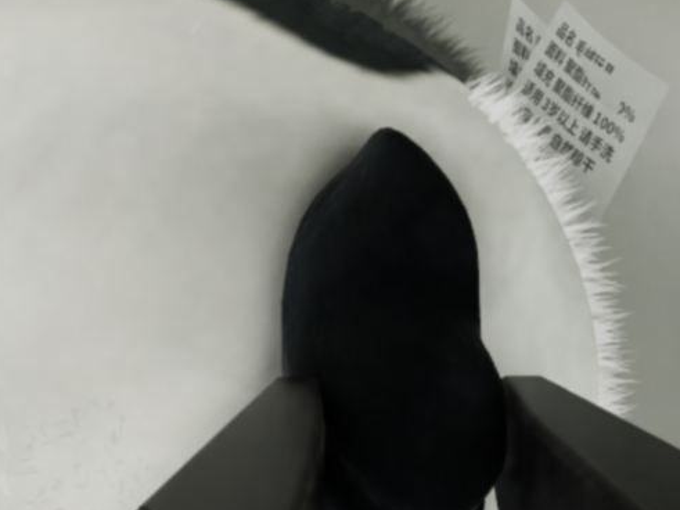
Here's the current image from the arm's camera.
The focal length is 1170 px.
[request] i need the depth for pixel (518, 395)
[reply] roughly 10.2 cm
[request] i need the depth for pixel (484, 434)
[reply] roughly 10.2 cm
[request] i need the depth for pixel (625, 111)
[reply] roughly 16.7 cm
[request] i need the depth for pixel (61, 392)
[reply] roughly 11.4 cm
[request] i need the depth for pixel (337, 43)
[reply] roughly 12.9 cm
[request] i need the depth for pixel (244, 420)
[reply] roughly 9.4 cm
